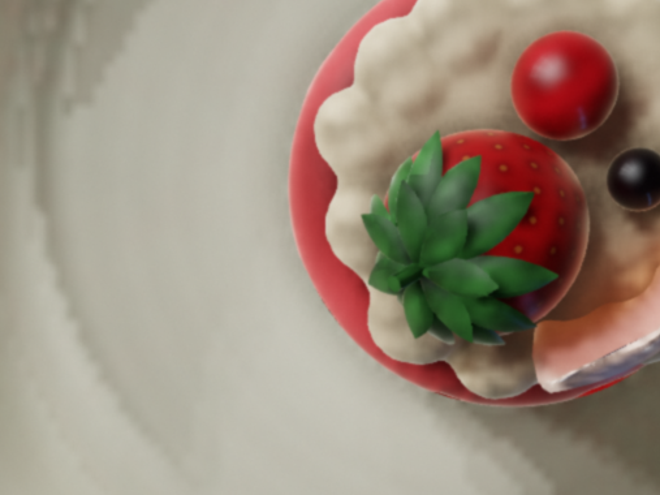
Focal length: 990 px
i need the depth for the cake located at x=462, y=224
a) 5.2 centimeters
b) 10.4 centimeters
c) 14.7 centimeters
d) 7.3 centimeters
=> b
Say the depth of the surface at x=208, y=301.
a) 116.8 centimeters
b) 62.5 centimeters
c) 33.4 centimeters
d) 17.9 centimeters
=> d
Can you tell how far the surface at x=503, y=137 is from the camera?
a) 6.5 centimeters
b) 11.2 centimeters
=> b
